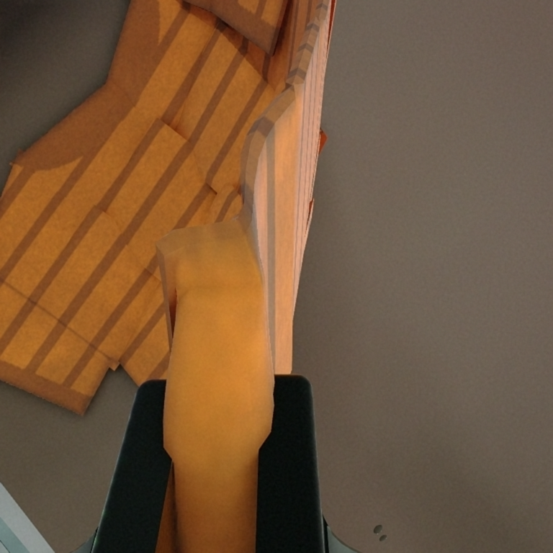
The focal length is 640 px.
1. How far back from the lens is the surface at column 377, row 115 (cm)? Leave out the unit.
42.8
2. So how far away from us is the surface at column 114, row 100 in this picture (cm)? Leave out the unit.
41.6
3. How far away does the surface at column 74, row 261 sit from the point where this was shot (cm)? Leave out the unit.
43.0
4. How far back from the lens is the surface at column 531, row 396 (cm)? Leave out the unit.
45.4
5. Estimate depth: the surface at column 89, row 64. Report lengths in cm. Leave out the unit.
42.1
